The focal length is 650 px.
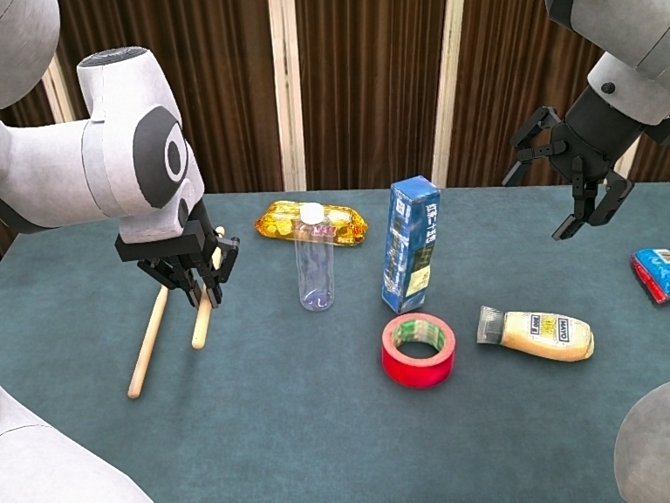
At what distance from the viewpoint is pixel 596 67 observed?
0.667m

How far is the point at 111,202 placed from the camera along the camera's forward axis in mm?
591

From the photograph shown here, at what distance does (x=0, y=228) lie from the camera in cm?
142.1

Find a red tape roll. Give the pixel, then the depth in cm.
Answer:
[427, 332], 94.8 cm

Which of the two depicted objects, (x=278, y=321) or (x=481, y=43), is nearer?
(x=278, y=321)

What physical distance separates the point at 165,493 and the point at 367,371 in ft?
1.026

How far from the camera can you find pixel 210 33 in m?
1.318

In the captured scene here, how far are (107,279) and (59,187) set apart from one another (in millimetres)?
539

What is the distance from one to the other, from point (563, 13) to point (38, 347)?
0.841 m

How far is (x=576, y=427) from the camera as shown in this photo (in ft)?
2.761

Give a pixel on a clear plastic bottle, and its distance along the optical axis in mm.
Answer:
(321, 281), 978 mm

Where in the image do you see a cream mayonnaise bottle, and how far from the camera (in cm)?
(524,326), 92.3 cm

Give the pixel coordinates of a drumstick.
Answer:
(205,301)

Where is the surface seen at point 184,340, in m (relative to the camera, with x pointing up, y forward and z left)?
(-0.134, 0.979, 0.228)

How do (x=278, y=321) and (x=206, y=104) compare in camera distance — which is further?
(x=206, y=104)

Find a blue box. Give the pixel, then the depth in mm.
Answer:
[407, 279], 964 mm

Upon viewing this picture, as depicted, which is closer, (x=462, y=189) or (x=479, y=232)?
(x=479, y=232)

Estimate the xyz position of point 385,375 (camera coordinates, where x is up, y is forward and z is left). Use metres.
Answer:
(-0.176, 0.916, -0.071)

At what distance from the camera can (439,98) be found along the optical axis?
1761 mm

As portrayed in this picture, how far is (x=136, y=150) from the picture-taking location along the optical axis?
22.67 inches

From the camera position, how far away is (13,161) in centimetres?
57.3

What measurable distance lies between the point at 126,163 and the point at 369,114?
3.632ft
